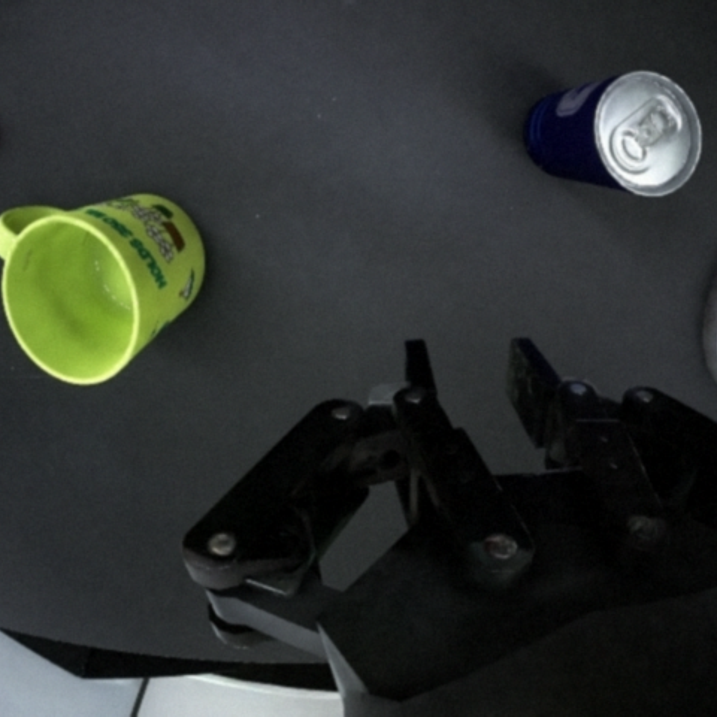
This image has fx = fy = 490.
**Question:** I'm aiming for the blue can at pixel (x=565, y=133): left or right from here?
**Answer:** right

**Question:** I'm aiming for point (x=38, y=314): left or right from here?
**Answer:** left

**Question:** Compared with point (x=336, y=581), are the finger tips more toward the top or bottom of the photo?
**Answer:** top

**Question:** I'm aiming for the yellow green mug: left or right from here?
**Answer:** left

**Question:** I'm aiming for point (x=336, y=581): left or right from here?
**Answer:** left

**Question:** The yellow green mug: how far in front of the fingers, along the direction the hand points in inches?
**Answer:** 4.9 inches

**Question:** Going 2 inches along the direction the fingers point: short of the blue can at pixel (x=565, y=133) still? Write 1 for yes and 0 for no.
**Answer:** 1

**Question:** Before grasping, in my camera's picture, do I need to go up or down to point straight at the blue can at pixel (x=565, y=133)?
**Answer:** up

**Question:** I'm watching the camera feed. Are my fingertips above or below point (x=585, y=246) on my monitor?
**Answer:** below

